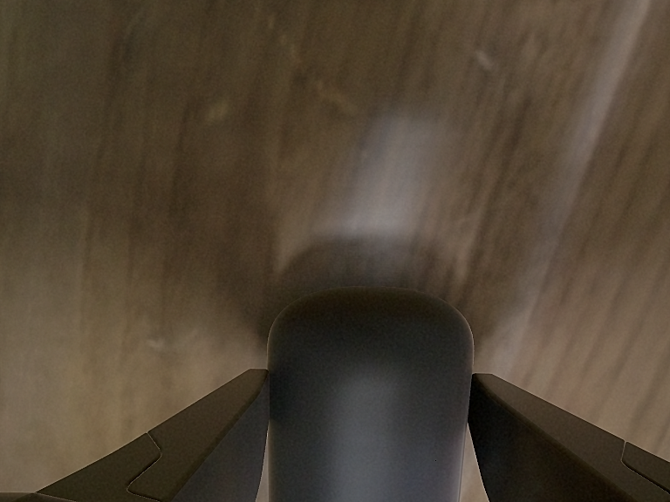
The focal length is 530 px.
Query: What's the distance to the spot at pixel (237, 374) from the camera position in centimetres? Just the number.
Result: 12.1
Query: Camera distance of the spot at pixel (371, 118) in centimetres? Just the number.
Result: 10.7
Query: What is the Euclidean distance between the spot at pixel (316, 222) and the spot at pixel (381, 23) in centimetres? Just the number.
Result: 4.2
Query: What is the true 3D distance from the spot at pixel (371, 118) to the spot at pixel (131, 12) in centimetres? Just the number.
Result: 5.1
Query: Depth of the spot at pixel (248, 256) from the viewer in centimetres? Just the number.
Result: 11.5
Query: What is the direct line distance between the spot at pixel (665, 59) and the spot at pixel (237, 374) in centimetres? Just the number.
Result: 11.2
